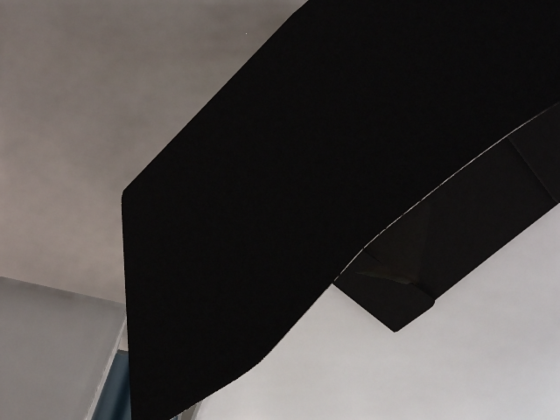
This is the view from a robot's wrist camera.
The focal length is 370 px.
closer one? point (485,257) / point (155,185)
Format: JSON
Answer: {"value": "point (155,185)"}
I wonder if point (299,292) is further away from the camera than point (249,139). Format: JSON
Answer: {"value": false}
Point (167,228) — depth in mm? Format: JSON
Answer: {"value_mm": 173}
Less than 100 mm from the camera: is that where point (136,259) is? Format: JSON
Answer: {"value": false}
Estimate how far point (155,185) lies from point (136,259) in the physical scene. (Unit: mm) Format: JSON
Answer: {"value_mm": 43}
Point (379,99) is how far from the camera in mm? Format: JSON
Answer: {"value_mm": 126}
Measure point (167,228) to point (299,292), straight line. (Unit: mm) Format: JSON
Answer: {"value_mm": 87}
